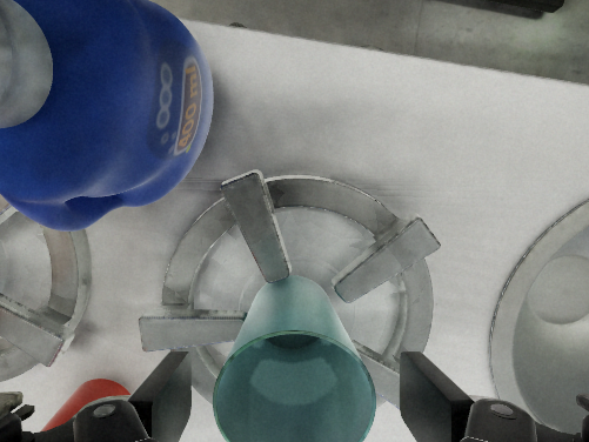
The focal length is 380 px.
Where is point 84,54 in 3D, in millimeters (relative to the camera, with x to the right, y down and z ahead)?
(-43, -33, 76)

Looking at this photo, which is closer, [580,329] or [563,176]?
[563,176]

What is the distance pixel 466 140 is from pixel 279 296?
0.114 meters

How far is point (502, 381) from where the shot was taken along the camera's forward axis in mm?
199

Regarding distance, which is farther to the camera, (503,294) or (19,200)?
(503,294)

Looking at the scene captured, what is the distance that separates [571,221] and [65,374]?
0.267 metres

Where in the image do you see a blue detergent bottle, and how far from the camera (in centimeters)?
(61, 174), 8.3 centimeters

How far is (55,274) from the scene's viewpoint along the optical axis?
17.4 centimetres

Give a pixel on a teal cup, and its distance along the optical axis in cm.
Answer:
[275, 380], 15.6 cm

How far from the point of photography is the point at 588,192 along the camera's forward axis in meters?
0.186

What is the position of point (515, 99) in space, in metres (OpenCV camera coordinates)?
(0.099, -0.055, 0.177)

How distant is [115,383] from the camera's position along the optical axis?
19.5 centimetres

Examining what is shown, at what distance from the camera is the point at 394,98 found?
17.5 centimetres

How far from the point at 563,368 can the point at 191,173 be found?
0.875 ft

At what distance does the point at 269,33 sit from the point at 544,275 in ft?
0.755

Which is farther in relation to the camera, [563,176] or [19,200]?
[563,176]

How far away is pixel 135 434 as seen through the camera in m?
0.069

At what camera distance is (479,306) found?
0.195 m

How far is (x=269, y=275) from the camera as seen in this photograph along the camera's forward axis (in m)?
0.163
